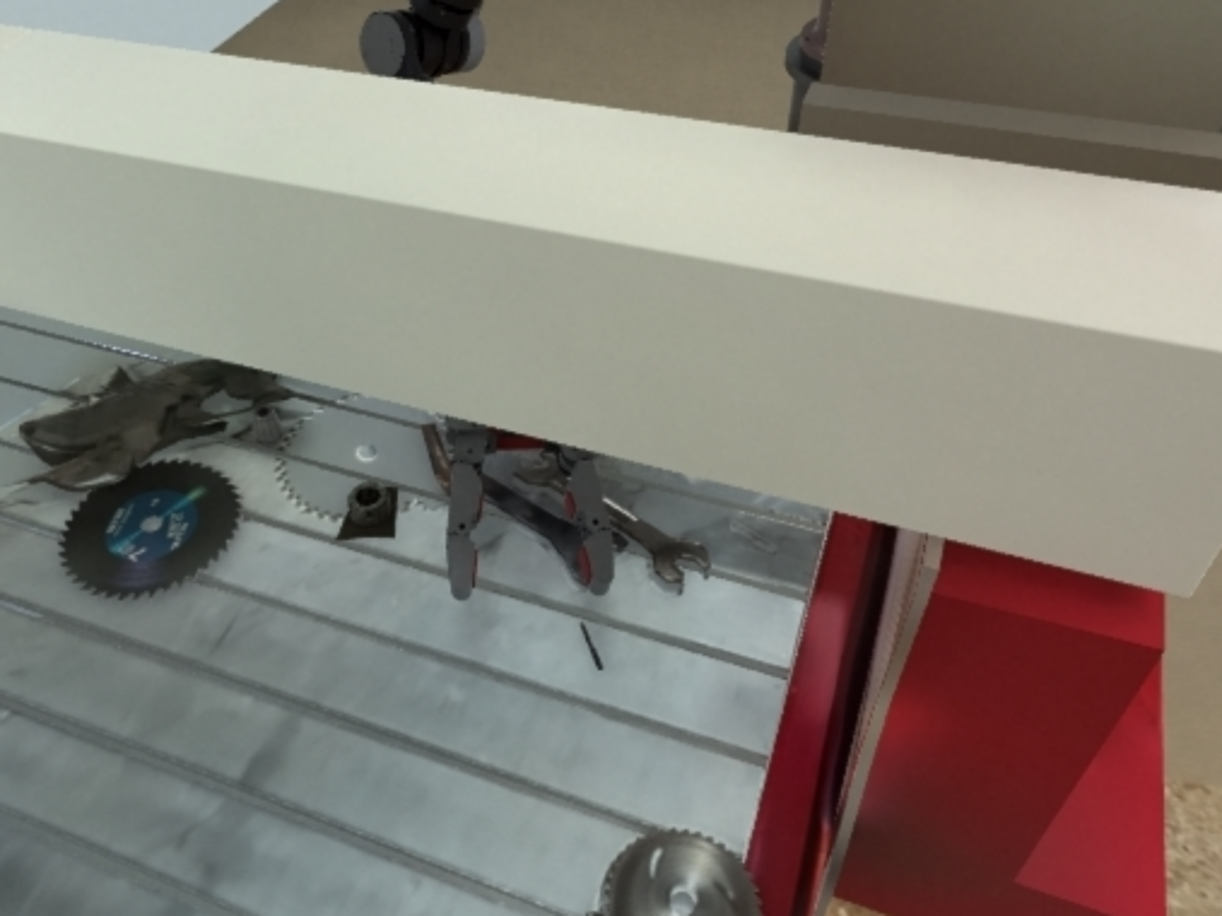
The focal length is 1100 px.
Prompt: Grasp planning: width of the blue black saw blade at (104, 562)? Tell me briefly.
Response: I'd put it at 19cm.

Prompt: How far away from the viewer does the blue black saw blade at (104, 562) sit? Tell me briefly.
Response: Its depth is about 111cm.

